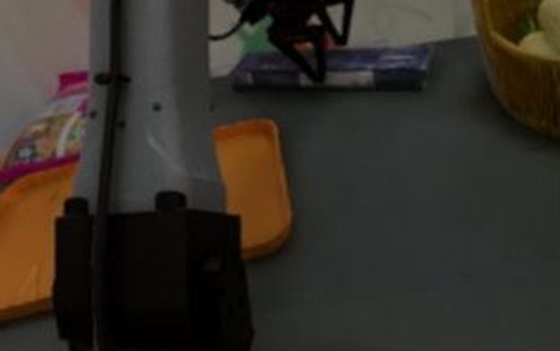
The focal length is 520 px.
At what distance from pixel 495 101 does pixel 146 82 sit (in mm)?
415

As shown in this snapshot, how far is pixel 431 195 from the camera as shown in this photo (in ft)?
1.464

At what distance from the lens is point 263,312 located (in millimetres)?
391

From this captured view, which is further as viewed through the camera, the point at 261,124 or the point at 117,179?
the point at 261,124

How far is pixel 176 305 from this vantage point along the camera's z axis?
0.753 feet

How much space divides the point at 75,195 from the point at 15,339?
9.70 inches

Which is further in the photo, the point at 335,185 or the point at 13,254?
the point at 13,254

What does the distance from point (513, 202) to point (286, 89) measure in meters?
0.345

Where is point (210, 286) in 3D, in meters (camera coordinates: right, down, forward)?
(-0.031, 0.051, 0.239)

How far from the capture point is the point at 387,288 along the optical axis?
377 mm

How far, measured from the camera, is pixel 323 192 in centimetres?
49.0

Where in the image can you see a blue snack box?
(275, 64)

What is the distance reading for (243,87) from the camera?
69.8 centimetres

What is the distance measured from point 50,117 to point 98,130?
486 millimetres

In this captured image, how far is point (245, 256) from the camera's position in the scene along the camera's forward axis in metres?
0.436

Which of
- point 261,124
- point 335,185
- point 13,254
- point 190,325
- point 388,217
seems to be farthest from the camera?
point 261,124

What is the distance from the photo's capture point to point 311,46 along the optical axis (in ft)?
2.515

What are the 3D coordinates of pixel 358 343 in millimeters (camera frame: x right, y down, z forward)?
(55, 115, 346)
